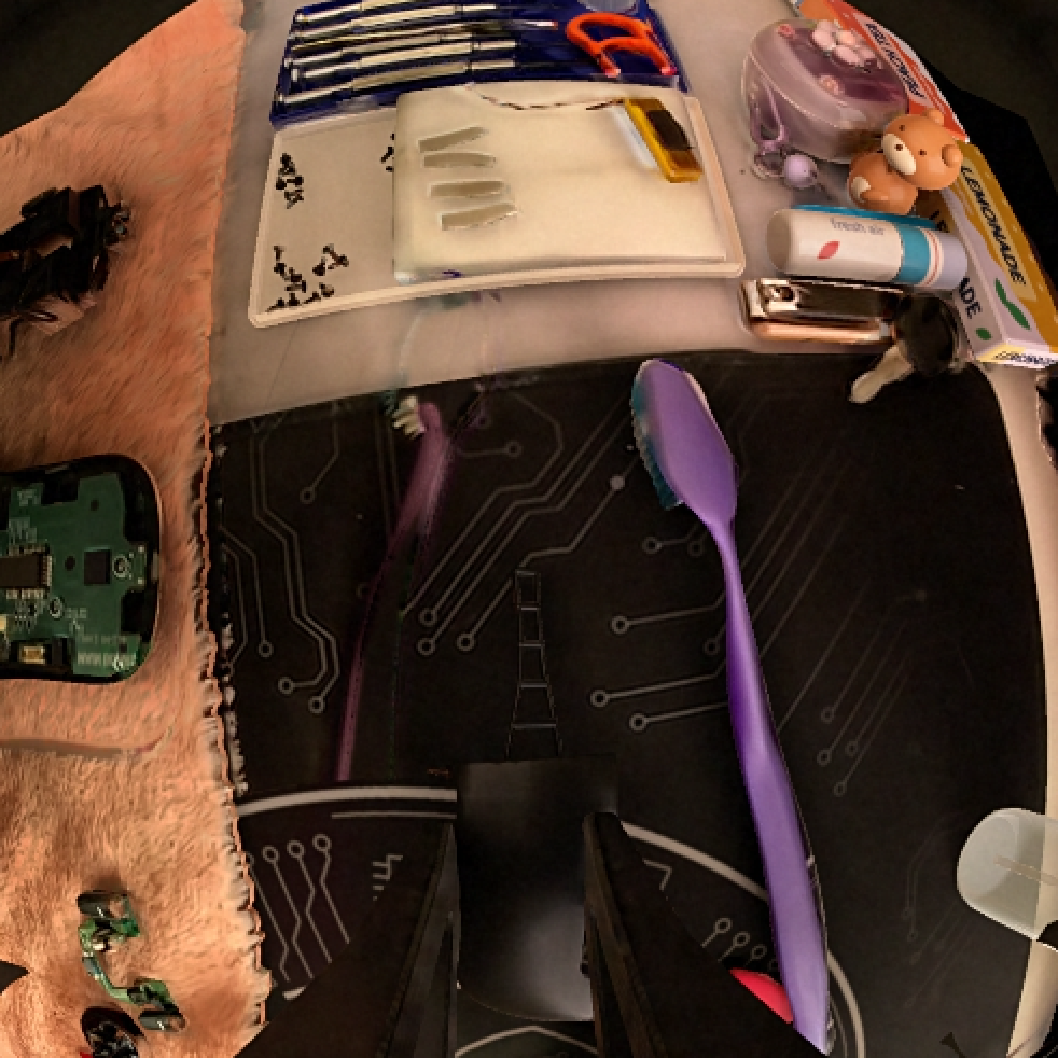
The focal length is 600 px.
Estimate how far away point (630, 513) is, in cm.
12.8
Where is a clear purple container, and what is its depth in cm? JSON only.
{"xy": [839, 72], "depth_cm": 10.8}
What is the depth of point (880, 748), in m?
0.124
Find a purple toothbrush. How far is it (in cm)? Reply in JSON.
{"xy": [692, 468], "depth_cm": 11.1}
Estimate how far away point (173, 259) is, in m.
0.132
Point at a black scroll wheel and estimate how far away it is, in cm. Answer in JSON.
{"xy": [115, 1041], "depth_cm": 10.5}
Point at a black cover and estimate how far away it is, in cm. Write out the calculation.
Position in the image: (529, 977)
Edge pixels: (456, 791), (618, 797)
Size in pixels = √((618 − 456)² + (797 − 791)²) = 162 px
Real size ≈ 2.8 cm
Depth = focal length × real size ÷ size in pixels = 600 × 2.8 ÷ 162 = 10.4 cm
